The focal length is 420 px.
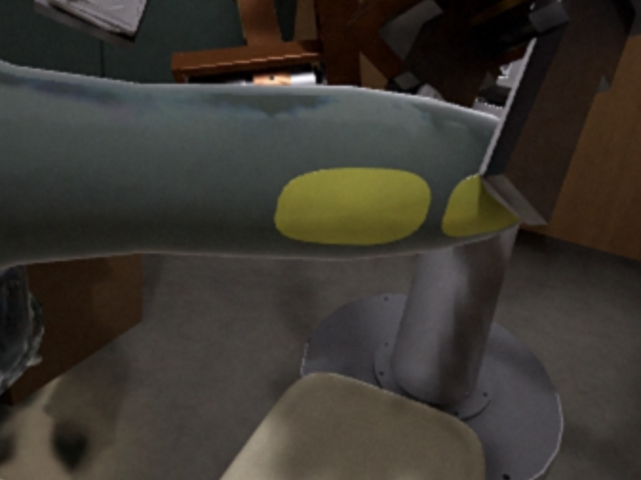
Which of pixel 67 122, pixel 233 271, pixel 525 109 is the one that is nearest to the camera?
pixel 67 122

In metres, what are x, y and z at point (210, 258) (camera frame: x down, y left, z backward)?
(0.053, 0.420, -1.910)

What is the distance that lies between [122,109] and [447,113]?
0.052 m

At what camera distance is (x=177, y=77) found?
0.338 metres

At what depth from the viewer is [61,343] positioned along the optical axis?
1284mm

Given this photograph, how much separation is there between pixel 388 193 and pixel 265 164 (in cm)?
1.9

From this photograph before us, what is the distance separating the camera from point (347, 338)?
0.965m

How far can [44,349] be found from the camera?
49.02 inches

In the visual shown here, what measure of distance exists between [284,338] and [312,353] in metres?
0.593

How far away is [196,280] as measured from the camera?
1.754m

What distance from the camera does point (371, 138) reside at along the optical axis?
6.2cm

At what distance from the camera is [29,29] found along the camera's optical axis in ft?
4.874

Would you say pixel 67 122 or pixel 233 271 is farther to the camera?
pixel 233 271

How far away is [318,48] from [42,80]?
1.070 feet

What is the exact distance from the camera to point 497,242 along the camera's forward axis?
658 millimetres

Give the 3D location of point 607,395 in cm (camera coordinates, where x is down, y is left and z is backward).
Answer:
(52.4, -98.4, -133.1)

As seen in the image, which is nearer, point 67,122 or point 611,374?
point 67,122

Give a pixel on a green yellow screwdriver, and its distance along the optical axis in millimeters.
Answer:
[61, 170], 47 millimeters
